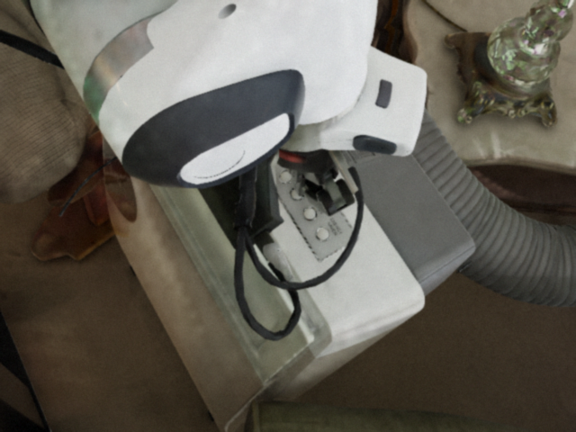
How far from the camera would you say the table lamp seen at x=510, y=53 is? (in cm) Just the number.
98.4

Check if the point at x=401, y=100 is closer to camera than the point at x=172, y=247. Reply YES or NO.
YES

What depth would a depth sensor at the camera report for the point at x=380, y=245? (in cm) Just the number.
64.1

